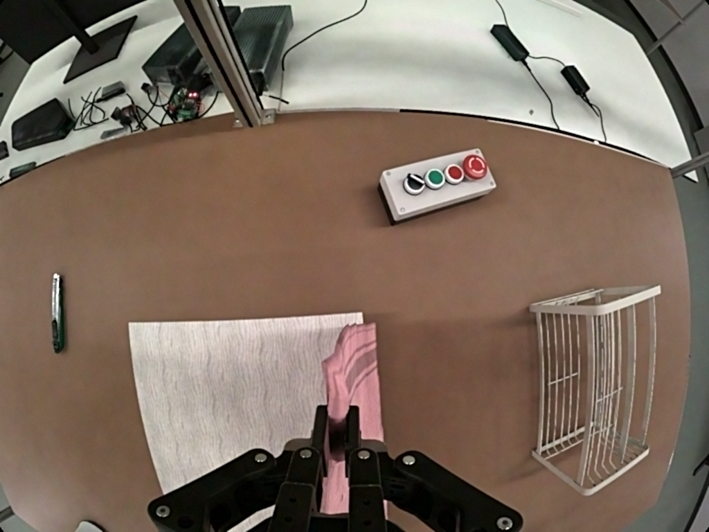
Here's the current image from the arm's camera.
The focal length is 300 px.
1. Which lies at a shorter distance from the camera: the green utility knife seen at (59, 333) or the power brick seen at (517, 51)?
green utility knife
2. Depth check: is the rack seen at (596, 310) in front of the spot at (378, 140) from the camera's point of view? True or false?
true
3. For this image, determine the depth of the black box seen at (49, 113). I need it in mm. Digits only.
449
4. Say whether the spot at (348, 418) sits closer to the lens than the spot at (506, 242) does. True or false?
true
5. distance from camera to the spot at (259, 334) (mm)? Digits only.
382
